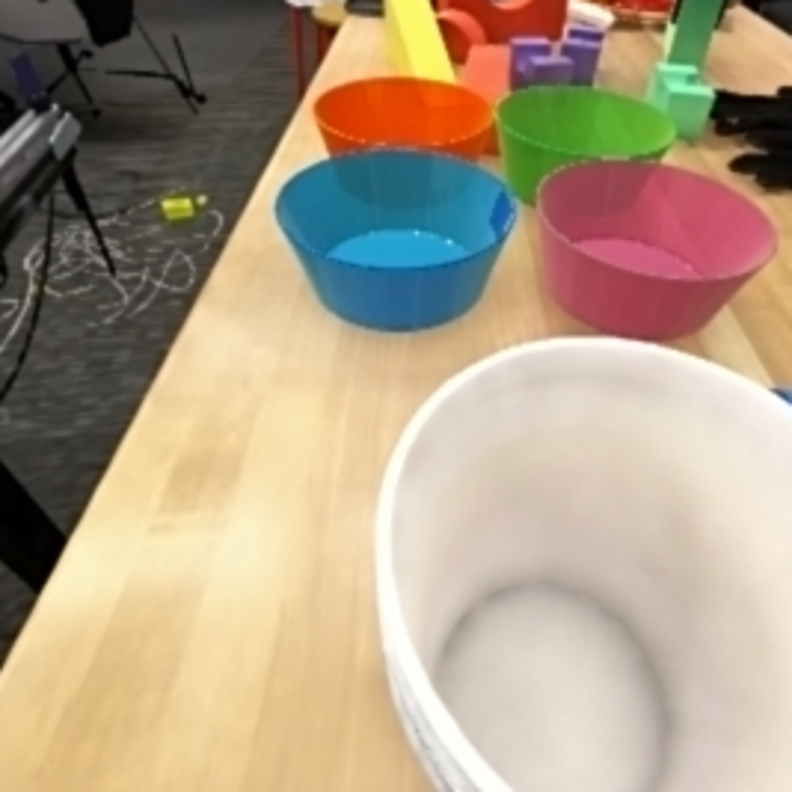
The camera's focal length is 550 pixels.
Not the length, the width: how wide is the pink bowl near x=603, y=238 (inches)? Roughly 4.4 inches.
Can the hand, opened 7 inches, get around the blue bowl near x=434, y=220? (Y/N) Y
